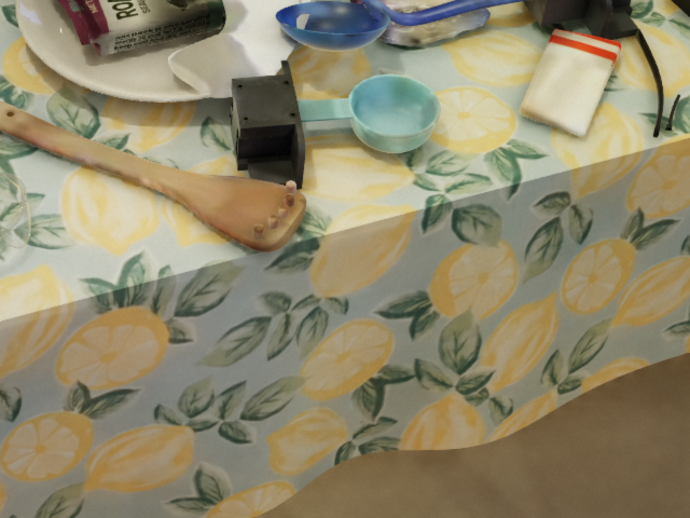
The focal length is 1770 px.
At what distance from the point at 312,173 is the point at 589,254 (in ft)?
0.803

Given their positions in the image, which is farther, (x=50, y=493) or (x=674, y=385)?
(x=674, y=385)

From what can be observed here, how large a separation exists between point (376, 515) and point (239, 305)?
79.8 cm

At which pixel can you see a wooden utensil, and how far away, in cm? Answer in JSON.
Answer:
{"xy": [212, 200], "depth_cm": 124.7}

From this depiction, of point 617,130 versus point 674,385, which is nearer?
point 617,130

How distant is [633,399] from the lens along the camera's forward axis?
215.1 centimetres

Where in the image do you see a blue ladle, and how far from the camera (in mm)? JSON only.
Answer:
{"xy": [344, 35], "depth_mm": 1299}

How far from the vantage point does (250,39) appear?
1.328m

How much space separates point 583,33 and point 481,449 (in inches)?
31.03

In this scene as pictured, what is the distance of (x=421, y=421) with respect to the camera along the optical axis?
143.9 cm

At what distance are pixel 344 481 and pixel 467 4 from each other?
792 millimetres

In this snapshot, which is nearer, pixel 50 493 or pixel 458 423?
pixel 50 493

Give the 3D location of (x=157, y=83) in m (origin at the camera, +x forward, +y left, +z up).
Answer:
(1.335, 0.141, 0.132)

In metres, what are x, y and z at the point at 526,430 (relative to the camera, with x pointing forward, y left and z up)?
(2.106, -0.217, -0.204)

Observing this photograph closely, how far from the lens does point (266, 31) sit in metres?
1.347

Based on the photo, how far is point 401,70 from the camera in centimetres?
137.9

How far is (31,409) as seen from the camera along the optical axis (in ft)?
4.082

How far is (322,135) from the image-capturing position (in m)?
1.322

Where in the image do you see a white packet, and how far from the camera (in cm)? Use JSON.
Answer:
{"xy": [578, 86], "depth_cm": 136.4}

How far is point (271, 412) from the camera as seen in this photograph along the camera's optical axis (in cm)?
134.1
